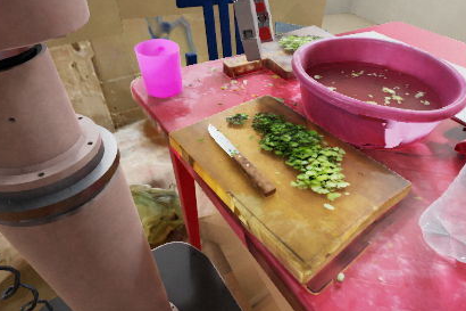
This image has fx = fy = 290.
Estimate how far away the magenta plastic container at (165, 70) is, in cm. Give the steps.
Actual size ≈ 13.6 cm
Edge pixels: (153, 38), (170, 96)
Size in the image = √((170 − 153)² + (96 − 38)²) = 60 px
Depth = focal length × actual size / size in the image = 290 × 13.6 / 60 = 65.7 cm
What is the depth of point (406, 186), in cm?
46.3
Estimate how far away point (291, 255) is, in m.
0.36
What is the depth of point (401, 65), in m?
0.71
